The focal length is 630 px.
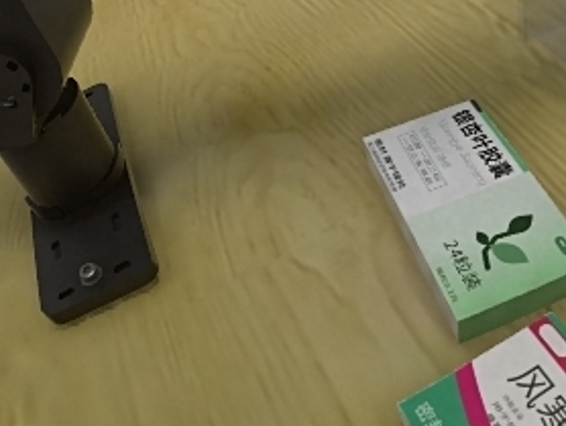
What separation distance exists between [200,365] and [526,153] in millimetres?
202

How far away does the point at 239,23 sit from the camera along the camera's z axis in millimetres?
485

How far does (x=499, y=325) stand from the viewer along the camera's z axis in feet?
0.844

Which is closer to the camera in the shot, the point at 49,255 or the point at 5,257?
the point at 49,255

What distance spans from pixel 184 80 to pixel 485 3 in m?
0.229

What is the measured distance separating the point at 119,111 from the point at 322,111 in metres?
0.158

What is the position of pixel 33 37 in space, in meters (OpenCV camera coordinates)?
(-0.119, -0.080, 0.271)

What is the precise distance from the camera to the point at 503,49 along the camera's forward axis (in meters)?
0.381

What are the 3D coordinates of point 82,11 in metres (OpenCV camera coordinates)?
(-0.110, -0.106, 0.314)

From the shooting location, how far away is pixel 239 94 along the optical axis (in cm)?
42.0

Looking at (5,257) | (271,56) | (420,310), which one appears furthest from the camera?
(271,56)

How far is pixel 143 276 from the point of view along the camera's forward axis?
0.320m

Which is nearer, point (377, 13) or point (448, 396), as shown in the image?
point (448, 396)

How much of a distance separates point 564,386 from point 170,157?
27.3 cm

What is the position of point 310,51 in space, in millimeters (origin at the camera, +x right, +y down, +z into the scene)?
(19, -114, 432)

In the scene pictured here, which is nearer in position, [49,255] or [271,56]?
[49,255]

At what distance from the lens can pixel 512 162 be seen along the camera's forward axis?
29.1cm

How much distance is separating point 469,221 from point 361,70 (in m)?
0.164

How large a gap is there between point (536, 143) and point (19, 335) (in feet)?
1.009

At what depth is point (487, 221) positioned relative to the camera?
0.273 m

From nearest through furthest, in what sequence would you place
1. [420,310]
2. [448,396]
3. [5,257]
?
[448,396] < [420,310] < [5,257]

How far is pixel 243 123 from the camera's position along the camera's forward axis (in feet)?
1.305

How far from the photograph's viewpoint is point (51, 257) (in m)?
0.343
